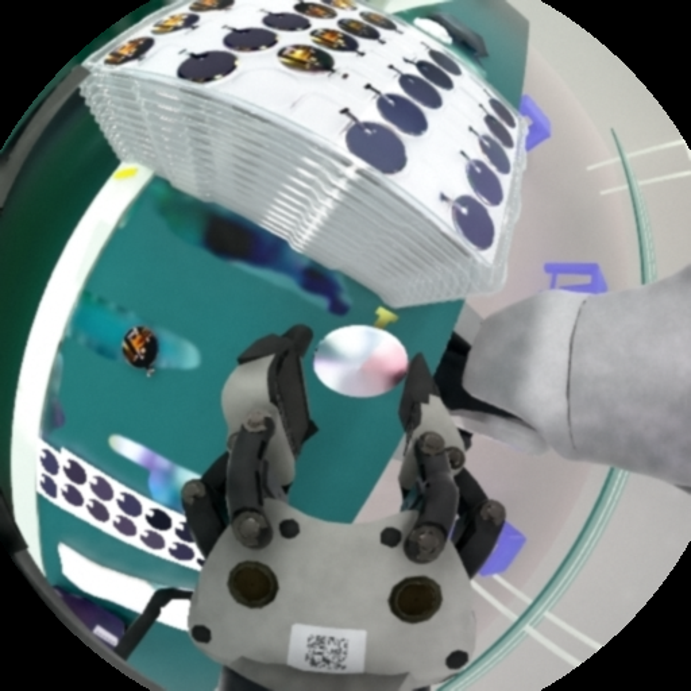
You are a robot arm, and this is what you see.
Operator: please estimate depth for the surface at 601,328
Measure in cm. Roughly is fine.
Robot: The surface at 601,328 sits about 19 centimetres away.
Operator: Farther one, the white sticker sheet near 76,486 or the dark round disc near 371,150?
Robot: The white sticker sheet lies farther out.
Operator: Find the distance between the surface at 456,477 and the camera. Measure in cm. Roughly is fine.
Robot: Around 8 centimetres.
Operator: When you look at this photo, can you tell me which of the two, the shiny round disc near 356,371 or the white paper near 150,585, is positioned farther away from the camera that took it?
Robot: My answer is the white paper.
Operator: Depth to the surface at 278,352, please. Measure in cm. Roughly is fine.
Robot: The camera is 9 centimetres from the surface at 278,352.
